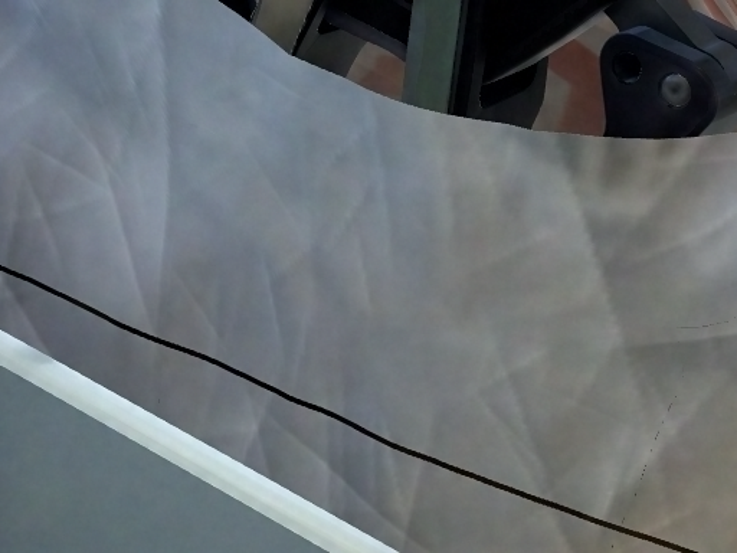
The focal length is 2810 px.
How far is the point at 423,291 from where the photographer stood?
44.5cm

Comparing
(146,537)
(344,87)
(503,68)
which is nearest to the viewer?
(146,537)

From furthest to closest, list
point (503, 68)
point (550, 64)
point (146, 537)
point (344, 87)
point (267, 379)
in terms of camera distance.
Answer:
1. point (550, 64)
2. point (503, 68)
3. point (267, 379)
4. point (344, 87)
5. point (146, 537)

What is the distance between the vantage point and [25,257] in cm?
49.3

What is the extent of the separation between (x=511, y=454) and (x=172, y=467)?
3.69 inches

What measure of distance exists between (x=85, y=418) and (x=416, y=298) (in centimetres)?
8.2

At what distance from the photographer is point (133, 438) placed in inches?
14.77

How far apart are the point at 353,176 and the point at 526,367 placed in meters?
0.04

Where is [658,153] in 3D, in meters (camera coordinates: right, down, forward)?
(0.043, -0.018, 0.413)

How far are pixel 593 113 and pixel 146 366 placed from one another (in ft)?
0.86

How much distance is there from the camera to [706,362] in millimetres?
427

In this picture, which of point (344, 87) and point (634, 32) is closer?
point (344, 87)

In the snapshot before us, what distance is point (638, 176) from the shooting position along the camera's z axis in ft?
1.36

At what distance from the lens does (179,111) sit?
46.2 centimetres

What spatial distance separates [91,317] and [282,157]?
0.06 m

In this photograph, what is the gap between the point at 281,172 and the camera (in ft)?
1.48

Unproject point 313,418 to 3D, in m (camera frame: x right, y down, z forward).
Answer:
(-0.009, 0.024, 0.469)

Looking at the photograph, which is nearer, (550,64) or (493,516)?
(493,516)

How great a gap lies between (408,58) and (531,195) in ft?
0.31

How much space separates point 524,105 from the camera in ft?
1.76

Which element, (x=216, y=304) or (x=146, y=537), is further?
(x=216, y=304)

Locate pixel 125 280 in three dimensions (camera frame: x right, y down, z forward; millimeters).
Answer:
(-42, 1, 481)

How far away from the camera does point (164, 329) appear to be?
0.48 m
